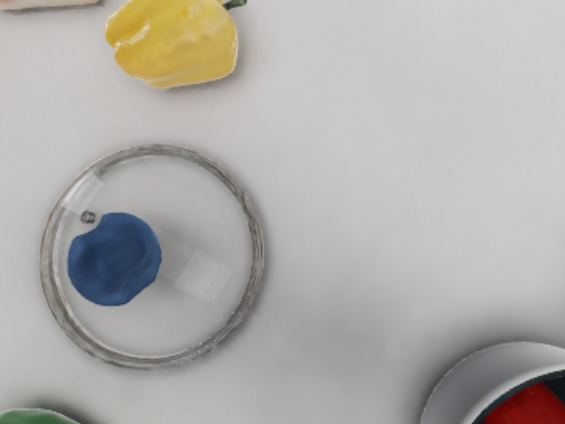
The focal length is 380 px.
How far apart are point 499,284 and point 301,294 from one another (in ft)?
0.497

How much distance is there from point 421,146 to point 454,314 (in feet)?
0.434

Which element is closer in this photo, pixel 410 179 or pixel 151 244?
pixel 151 244

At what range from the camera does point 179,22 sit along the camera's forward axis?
10.15 inches

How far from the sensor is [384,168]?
0.293 meters

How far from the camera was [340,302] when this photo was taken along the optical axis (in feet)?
0.952

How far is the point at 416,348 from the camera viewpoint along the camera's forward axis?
27.9 centimetres

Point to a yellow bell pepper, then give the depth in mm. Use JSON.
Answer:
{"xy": [176, 14], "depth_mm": 259}

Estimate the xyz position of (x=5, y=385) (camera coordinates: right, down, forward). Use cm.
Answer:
(-20.5, 13.2, 32.4)

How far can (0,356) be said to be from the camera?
32.6 centimetres

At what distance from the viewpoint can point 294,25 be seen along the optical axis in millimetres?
313

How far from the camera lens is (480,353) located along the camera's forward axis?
0.859 feet

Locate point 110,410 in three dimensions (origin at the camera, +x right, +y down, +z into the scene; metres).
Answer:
(-0.125, 0.149, 0.310)

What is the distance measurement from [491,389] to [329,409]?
123 mm

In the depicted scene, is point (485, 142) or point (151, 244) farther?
point (485, 142)

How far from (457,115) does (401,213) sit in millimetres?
91

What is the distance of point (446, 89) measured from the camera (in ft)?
0.953

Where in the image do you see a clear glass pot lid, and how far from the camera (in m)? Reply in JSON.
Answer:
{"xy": [124, 258], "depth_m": 0.272}
